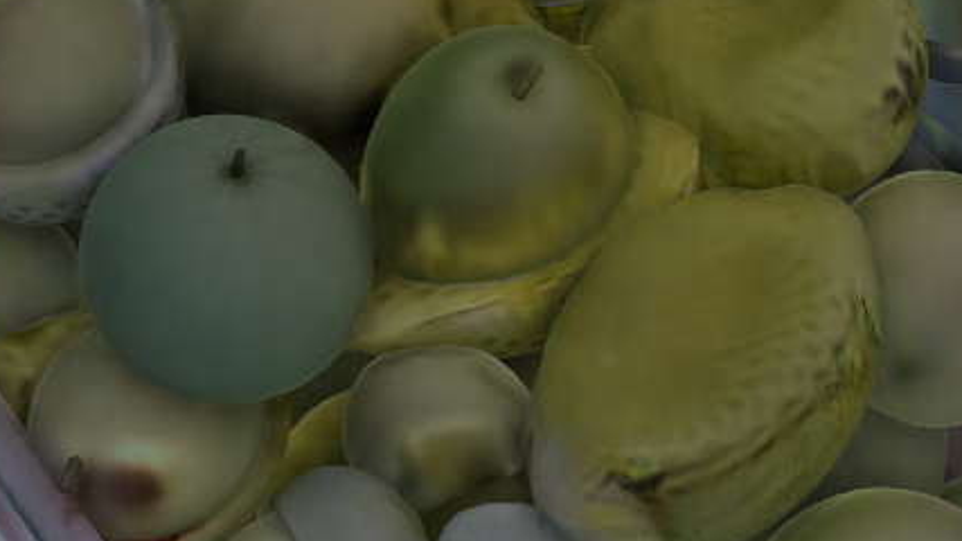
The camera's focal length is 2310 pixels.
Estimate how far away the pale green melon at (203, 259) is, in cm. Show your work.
Physical size ≈ 10.1 cm
Edges: (78, 259), (373, 259)
Apparent size = 373 − 78 = 295 px
Depth = focal length × physical size ÷ apparent size = 2310 × 10.1 ÷ 295 = 79.1 cm
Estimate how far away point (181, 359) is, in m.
0.77
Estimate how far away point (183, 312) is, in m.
0.76
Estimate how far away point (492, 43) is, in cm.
79.6
